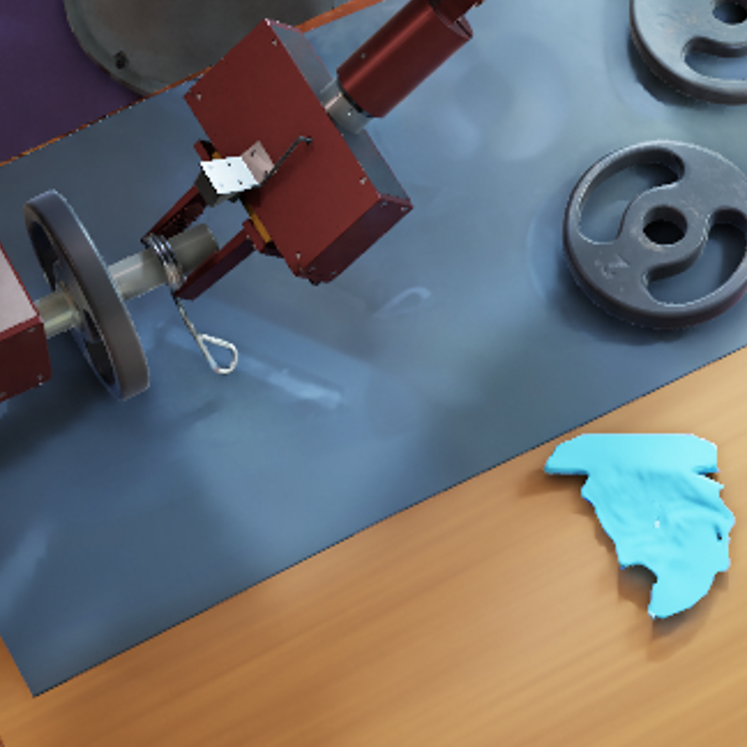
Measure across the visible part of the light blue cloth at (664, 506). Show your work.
Physical span ≈ 12.5 cm
Opposite edges: (611, 433), (714, 575)
Span in pixels = √((714 − 611)² + (575 − 433)²) = 175 px
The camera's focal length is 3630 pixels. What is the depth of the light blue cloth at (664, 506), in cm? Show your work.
Depth = focal length × physical span ÷ span in pixels = 3630 × 12.5 ÷ 175 = 259.3 cm
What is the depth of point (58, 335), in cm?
253.6
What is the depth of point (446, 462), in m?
2.505
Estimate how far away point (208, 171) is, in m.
2.426
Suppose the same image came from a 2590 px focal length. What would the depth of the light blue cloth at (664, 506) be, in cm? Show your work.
Depth = focal length × physical span ÷ span in pixels = 2590 × 12.5 ÷ 175 = 185.0 cm
